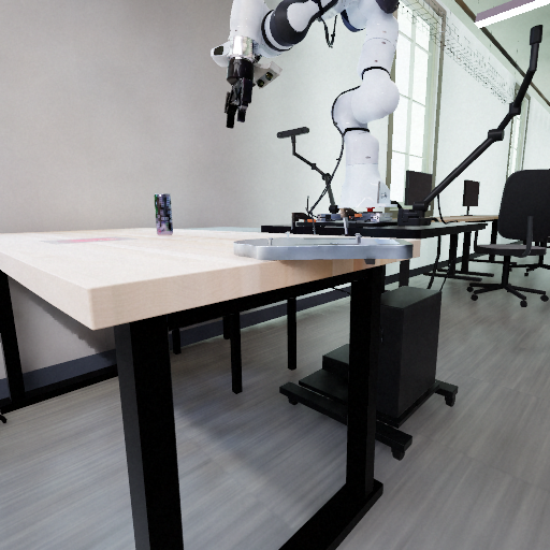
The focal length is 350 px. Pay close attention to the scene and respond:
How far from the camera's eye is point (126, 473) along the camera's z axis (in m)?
1.09

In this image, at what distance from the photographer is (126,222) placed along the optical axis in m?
1.82

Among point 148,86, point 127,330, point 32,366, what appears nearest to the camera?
point 127,330

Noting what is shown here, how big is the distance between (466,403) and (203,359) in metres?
1.31

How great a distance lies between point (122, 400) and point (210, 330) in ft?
5.95

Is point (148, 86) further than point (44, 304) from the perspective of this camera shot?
Yes

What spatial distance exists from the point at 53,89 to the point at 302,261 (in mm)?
1639

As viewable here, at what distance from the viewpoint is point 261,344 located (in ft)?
7.08

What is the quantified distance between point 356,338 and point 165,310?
60.9 cm

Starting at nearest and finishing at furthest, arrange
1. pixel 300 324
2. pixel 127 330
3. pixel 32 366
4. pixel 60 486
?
1. pixel 127 330
2. pixel 60 486
3. pixel 32 366
4. pixel 300 324

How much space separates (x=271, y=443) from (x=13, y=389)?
1.11 m

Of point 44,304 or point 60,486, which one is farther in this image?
point 44,304

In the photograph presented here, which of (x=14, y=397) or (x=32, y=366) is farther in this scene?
(x=32, y=366)

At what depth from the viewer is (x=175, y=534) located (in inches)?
19.92

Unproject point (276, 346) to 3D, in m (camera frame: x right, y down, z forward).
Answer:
(0.010, 0.438, 2.121)

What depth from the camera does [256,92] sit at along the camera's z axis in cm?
231.2

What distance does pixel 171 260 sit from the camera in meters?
0.52

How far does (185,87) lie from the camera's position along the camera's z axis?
1962mm

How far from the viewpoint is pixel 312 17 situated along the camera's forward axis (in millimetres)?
931

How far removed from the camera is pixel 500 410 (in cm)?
140.5

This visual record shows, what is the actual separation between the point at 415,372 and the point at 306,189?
1.86 m

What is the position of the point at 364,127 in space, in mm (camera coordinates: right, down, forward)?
(307, -505, 1183)

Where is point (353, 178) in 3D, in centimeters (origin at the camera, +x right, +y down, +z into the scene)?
(26.3, -32.0, 115.3)
